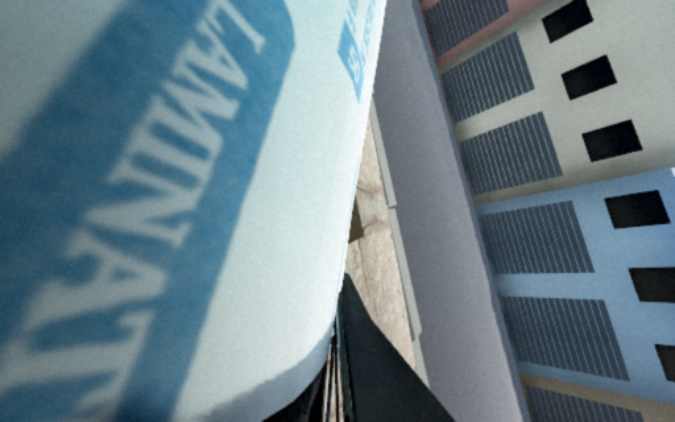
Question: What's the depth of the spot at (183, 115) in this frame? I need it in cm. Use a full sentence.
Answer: The spot at (183, 115) lies at roughly 2.1 centimeters from the camera.

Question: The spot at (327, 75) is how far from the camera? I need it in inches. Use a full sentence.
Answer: The camera is separated from the spot at (327, 75) by 1.6 inches.

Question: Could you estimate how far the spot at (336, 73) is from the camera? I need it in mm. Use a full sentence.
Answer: Relative to the camera, the spot at (336, 73) sits at a depth of 45 millimeters.

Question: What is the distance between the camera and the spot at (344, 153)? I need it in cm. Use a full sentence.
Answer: The spot at (344, 153) lies at roughly 4.8 centimeters from the camera.

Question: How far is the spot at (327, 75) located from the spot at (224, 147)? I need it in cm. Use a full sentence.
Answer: The segment joining the spot at (327, 75) and the spot at (224, 147) has a length of 2.9 centimeters.

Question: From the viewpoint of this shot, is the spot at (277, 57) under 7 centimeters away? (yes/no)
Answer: Yes

